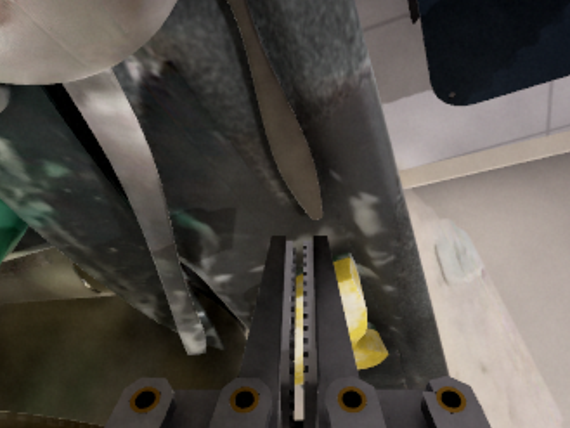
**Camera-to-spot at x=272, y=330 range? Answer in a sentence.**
I'd say 11.3 cm.

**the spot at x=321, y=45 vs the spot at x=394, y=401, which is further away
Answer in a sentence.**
The spot at x=321, y=45 is more distant.

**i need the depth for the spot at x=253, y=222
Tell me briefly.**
19.8 cm from the camera.

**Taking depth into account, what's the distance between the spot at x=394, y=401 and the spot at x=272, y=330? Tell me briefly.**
3.3 cm or so.

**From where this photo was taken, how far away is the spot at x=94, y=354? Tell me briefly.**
Maybe 25.6 cm.

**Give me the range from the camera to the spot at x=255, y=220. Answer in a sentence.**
It's roughly 19.7 cm from the lens.

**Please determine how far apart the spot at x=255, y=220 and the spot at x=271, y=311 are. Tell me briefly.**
Just about 8.2 cm.

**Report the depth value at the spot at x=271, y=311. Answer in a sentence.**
The depth is 11.9 cm.

